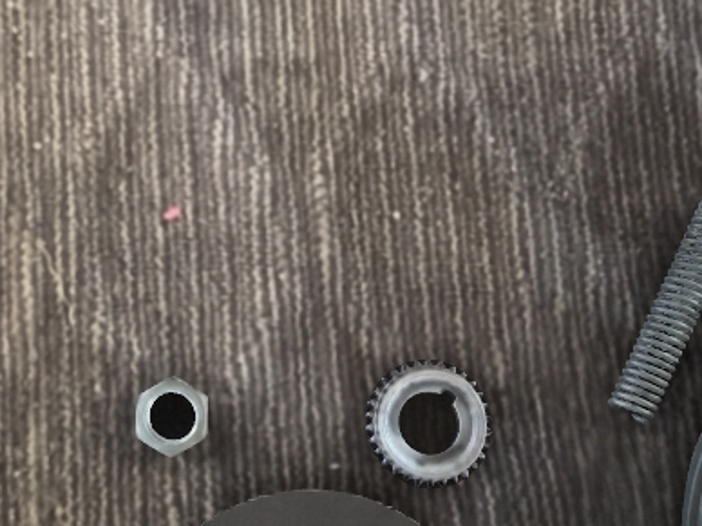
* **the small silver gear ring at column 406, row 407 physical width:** 1.4 inches
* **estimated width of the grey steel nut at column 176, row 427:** 0.8 inches
